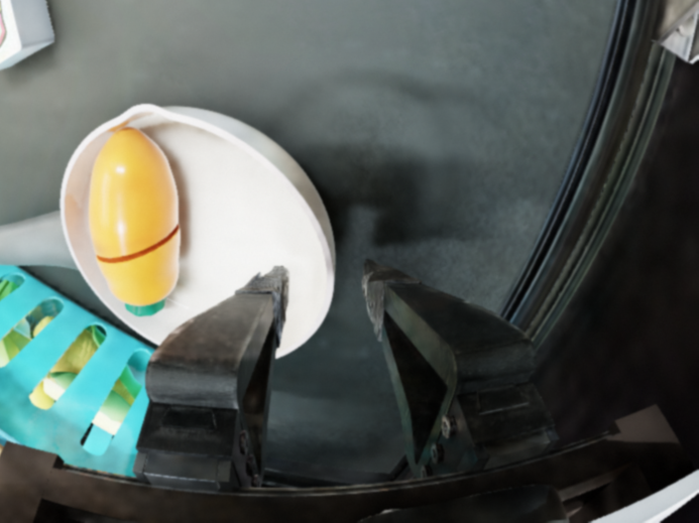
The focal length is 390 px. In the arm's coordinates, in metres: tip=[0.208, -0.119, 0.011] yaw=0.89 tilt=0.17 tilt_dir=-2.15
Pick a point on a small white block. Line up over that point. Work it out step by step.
Small white block: pixel (8, 12)
Spot straight below the gripper: (325, 259)
Offset right in the picture ≈ -0.123 m
Offset up in the picture ≈ 0.110 m
Picture right, in the arm's axes = (cos(yaw), sin(yaw)) = (cos(0.89), sin(0.89)) = (0.629, 0.777)
Picture up, in the arm's axes = (-sin(yaw), cos(yaw)) = (-0.777, 0.629)
Move = offset right × picture right + offset up × picture up = -0.123 × (0.629, 0.777) + 0.110 × (-0.777, 0.629) = (-0.163, -0.026) m
Target = tip + move = (0.208, -0.119) + (-0.163, -0.026) = (0.045, -0.145) m
Distance to move = √((-0.163)² + (-0.026)²) = 0.165 m
Lined up already (within 0.02 m)? 0.165 ≥ 0.02, so no
